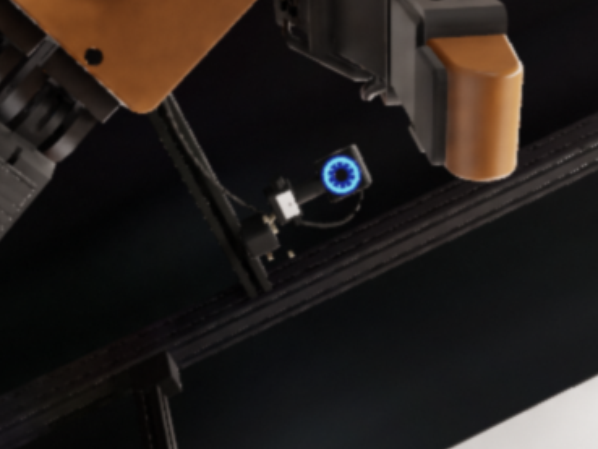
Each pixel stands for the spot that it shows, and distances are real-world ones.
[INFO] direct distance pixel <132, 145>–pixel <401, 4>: 1.29 meters.
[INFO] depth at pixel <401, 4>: 0.22 meters.
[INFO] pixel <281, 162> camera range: 1.62 meters.
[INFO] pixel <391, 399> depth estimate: 1.32 meters.
